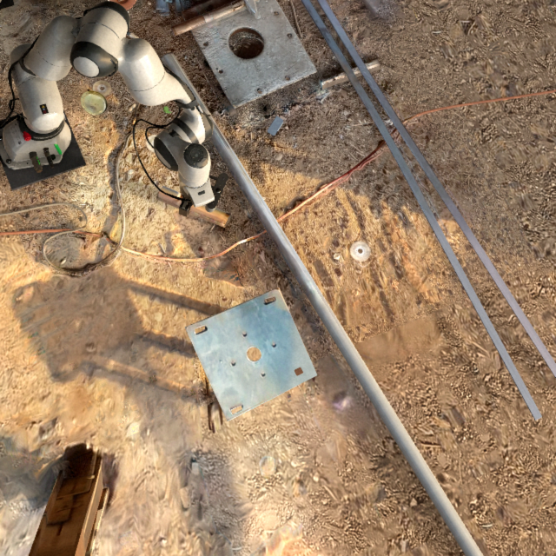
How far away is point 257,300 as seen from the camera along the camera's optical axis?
9.947 feet

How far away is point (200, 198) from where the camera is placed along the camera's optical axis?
2971 mm

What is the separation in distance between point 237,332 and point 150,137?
72.5 cm

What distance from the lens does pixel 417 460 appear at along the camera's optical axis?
10.079 ft

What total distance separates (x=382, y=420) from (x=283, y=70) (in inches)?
45.17

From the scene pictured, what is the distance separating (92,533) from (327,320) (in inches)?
37.21

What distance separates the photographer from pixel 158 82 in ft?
8.84

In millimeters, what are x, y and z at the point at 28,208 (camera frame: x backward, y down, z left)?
(-3155, -210, 759)

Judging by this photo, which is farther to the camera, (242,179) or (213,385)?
(242,179)

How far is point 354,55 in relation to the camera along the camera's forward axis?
3424 millimetres

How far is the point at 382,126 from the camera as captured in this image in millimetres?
3360

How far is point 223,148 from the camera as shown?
3.25 m

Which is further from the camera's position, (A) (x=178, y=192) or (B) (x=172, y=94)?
(A) (x=178, y=192)

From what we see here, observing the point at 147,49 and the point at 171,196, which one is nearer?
the point at 147,49

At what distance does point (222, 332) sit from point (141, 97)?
28.09 inches

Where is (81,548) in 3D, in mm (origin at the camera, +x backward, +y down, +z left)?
(-2559, 667, 485)

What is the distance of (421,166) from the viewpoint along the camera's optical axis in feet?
10.97
